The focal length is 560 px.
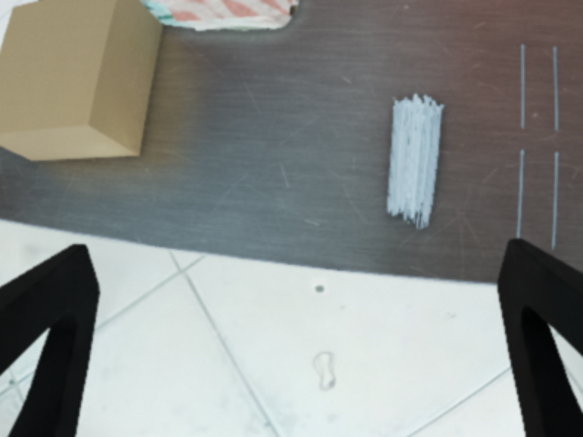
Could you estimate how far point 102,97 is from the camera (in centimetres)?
65.4

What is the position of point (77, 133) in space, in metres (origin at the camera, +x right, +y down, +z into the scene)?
(-0.272, -0.104, 0.661)

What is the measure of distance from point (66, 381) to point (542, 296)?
0.300 feet

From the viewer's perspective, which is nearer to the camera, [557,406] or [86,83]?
[557,406]

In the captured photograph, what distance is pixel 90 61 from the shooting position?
65.0 centimetres

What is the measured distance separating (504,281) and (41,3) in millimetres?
784

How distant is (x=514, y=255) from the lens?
4.22 inches

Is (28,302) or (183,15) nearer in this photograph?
(28,302)

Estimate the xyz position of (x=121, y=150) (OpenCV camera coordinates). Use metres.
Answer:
(-0.232, -0.090, 0.728)

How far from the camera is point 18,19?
710mm

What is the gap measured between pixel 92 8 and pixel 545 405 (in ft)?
2.388

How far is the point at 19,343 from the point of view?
8.3 centimetres

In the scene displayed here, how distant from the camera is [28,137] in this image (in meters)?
0.686

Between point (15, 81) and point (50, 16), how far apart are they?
10.3 centimetres

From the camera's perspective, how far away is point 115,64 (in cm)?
67.5

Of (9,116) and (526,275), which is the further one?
(9,116)

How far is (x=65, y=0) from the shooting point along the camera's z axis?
2.260 ft
